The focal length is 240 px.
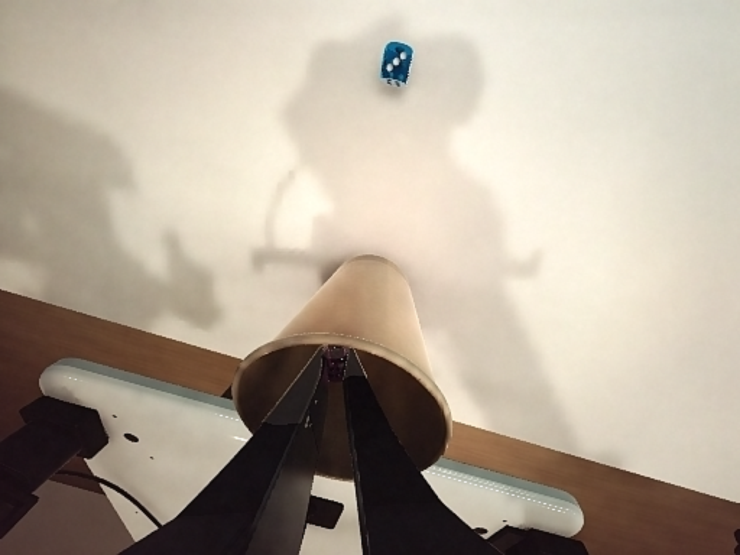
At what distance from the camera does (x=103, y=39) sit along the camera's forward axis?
0.118 m

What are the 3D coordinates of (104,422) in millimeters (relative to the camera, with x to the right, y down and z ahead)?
(-328, 180, 293)

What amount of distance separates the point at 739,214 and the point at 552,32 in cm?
13.3

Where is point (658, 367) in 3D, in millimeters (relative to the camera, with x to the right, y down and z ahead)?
(203, 64, 167)

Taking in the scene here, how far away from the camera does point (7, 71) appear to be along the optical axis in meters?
0.129

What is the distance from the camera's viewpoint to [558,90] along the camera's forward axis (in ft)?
0.351

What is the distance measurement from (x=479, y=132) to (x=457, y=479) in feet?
1.161

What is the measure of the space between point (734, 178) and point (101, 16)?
0.314 m

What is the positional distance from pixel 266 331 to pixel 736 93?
0.285m

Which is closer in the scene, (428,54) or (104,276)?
(428,54)

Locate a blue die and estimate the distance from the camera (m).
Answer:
(395, 58), 0.099 m

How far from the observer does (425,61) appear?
108 millimetres

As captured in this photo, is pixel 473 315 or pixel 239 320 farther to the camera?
pixel 239 320

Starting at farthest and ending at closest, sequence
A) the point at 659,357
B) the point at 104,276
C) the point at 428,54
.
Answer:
1. the point at 104,276
2. the point at 659,357
3. the point at 428,54

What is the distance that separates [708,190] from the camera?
117 millimetres

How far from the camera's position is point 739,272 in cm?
13.3

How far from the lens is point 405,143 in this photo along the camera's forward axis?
4.85 inches

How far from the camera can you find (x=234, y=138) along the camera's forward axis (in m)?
0.131
